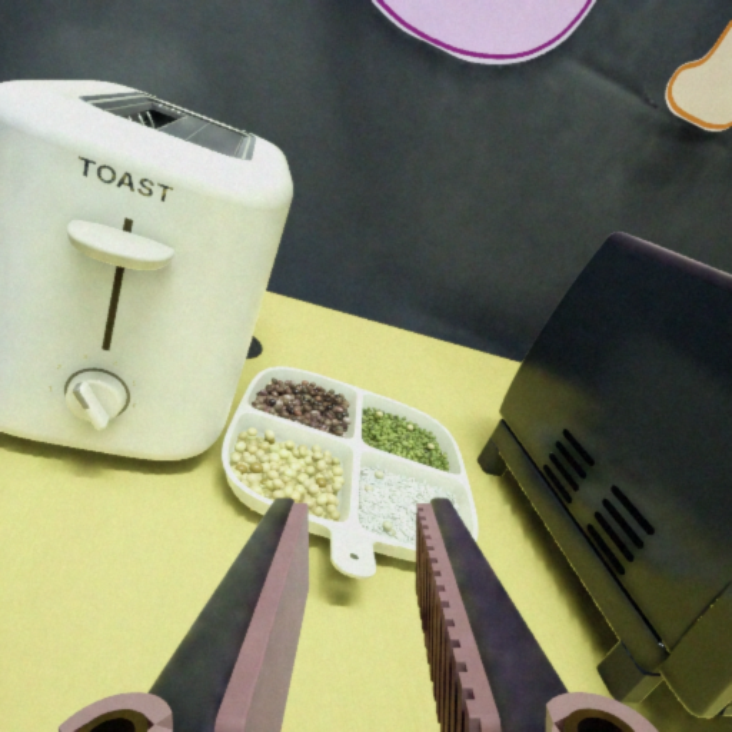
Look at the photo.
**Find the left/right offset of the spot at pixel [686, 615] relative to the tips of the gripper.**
Right 0.15 m

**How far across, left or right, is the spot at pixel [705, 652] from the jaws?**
Right 0.15 m

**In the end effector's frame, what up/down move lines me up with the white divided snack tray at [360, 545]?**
Down 0.07 m

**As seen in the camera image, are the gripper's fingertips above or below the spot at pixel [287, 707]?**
Above

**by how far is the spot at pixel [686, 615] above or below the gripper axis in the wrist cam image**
Down 0.09 m

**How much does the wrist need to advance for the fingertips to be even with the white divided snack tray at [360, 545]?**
0.14 m

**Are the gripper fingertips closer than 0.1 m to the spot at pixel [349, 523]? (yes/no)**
No

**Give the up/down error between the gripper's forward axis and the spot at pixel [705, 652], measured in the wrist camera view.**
Down 0.10 m

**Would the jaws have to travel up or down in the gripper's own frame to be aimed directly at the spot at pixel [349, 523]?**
Down

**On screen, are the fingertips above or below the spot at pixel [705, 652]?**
Above

